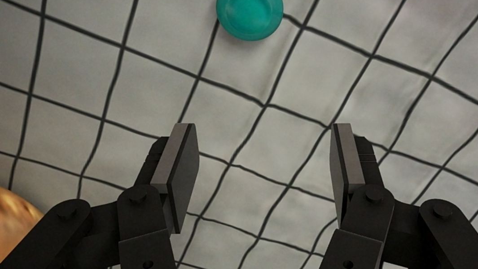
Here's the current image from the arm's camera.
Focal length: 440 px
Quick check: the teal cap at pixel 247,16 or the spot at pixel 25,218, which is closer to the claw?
It would be the teal cap at pixel 247,16.

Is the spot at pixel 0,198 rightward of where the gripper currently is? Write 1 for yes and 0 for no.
0

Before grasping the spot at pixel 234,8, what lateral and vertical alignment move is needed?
Shift 14 millimeters to the left and 38 millimeters up.

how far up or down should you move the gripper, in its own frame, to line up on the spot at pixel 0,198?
Looks like 66 millimeters down.

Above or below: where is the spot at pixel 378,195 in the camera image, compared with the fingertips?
The spot at pixel 378,195 appears below the fingertips in the camera image.

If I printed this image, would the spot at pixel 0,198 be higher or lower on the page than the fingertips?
In the image, the spot at pixel 0,198 appears lower than the fingertips.

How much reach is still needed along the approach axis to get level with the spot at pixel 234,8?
Estimated 53 millimeters.

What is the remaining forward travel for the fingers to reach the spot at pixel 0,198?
Around 43 millimeters to go.

